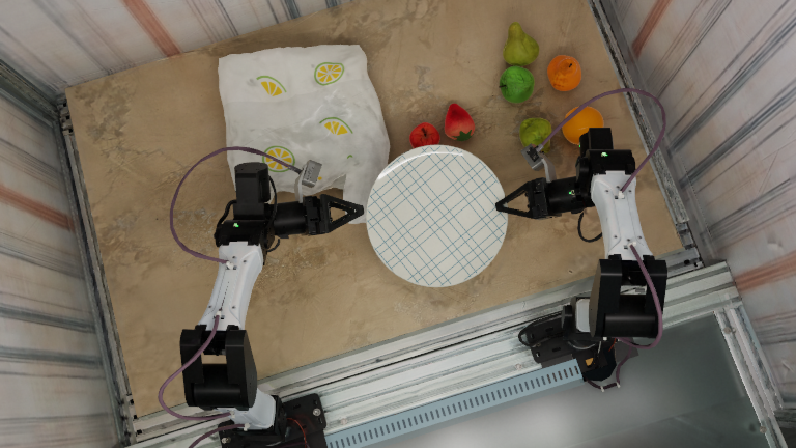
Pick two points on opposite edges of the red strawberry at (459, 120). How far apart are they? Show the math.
Actual size ≈ 7.1 cm
Opposite edges: (459, 105), (459, 140)
Size in pixels = 140 − 105 = 35 px
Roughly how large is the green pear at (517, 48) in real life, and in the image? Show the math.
Actual size ≈ 6.8 cm
Opposite edges: (507, 37), (531, 62)
Size in pixels = √((531 − 507)² + (62 − 37)²) = 35 px
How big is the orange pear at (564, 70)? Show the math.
Actual size ≈ 7.0 cm
Opposite edges: (564, 55), (564, 91)
Size in pixels = 91 − 55 = 36 px
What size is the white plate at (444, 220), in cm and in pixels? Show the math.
Actual size ≈ 25.3 cm
Opposite edges: (436, 145), (436, 287)
Size in pixels = 287 − 145 = 142 px
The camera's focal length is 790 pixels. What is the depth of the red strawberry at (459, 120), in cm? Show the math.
Distance from the camera = focal length × actual size ÷ size in pixels = 790 × 7.1 ÷ 35 = 160.3 cm
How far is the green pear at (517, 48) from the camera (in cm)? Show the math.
Distance from the camera = focal length × actual size ÷ size in pixels = 790 × 6.8 ÷ 35 = 153.5 cm
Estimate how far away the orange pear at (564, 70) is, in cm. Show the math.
Distance from the camera = focal length × actual size ÷ size in pixels = 790 × 7.0 ÷ 36 = 153.6 cm
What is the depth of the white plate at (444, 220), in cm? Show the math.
Distance from the camera = focal length × actual size ÷ size in pixels = 790 × 25.3 ÷ 142 = 140.8 cm
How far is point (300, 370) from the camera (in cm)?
151.9
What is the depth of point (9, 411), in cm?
121.7
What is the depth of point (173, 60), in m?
1.66
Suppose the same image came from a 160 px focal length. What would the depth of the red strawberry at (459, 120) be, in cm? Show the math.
Distance from the camera = focal length × actual size ÷ size in pixels = 160 × 7.1 ÷ 35 = 32.5 cm
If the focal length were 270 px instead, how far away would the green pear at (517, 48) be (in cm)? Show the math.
Distance from the camera = focal length × actual size ÷ size in pixels = 270 × 6.8 ÷ 35 = 52.5 cm
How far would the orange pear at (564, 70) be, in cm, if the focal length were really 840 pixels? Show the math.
Distance from the camera = focal length × actual size ÷ size in pixels = 840 × 7.0 ÷ 36 = 163.3 cm
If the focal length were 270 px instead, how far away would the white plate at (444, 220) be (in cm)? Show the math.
Distance from the camera = focal length × actual size ÷ size in pixels = 270 × 25.3 ÷ 142 = 48.1 cm
